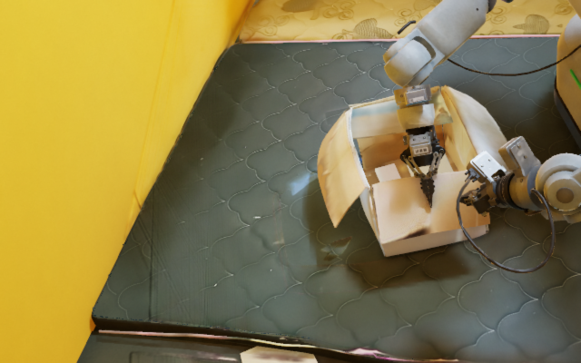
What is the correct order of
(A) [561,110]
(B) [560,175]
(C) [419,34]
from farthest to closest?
(A) [561,110] → (C) [419,34] → (B) [560,175]

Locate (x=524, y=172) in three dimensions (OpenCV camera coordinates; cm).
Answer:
(38.0, -1.4, 139.0)

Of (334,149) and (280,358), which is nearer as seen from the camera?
(280,358)

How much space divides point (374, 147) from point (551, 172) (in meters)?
0.851

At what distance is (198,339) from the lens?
1.929 m

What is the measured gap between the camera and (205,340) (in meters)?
1.923

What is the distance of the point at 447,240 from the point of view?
191.5 centimetres

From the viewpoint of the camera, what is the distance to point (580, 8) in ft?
5.572

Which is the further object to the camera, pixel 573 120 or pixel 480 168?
pixel 573 120

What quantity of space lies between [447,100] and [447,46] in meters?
0.255

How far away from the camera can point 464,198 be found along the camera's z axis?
158.4 centimetres

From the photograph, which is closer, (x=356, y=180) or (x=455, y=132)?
(x=356, y=180)

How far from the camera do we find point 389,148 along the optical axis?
7.046 feet

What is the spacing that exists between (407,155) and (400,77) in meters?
0.160

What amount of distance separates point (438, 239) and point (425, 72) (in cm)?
39.8

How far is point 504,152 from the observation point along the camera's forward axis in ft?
4.574

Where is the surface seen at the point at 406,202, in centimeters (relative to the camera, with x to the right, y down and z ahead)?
(24.2, 4.5, 178.8)

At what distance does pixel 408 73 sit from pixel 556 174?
489 mm

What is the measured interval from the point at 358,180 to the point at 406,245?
0.657 feet

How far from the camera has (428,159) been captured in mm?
1755

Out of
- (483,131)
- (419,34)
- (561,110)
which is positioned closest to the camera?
(419,34)

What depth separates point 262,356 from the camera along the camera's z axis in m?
1.848

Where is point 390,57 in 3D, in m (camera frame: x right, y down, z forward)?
(0.204, -0.252, 1.738)
